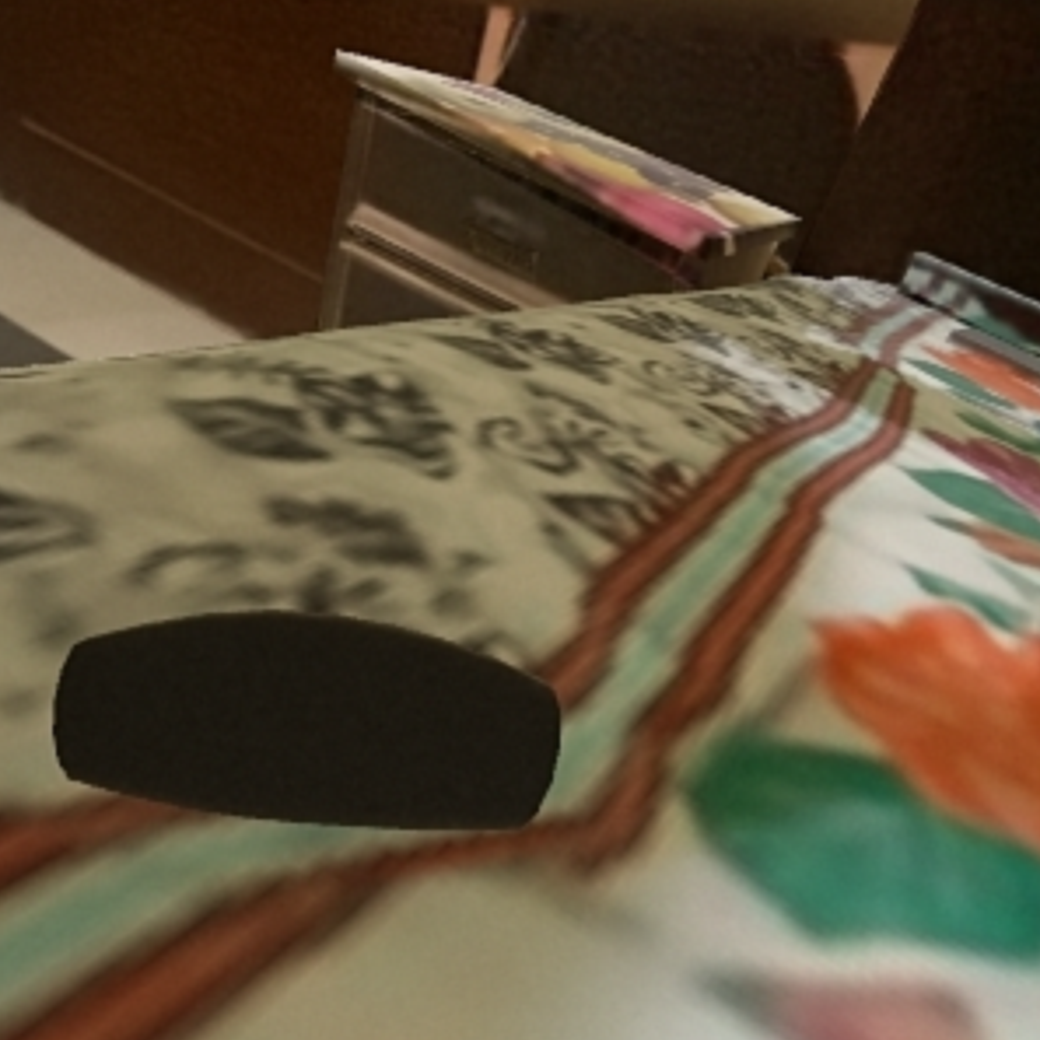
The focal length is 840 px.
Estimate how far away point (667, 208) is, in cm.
71.2
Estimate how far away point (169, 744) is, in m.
0.107
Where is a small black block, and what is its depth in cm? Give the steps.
Position in the image: (407, 740)
Endpoints: (56, 696), (559, 738)
Size in the image = √((559 - 56)² + (738 - 696)²) = 505 px
Physical size ≈ 6.8 cm
Depth = focal length × physical size / size in the image = 840 × 6.8 / 505 = 11.3 cm
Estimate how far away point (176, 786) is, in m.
0.109
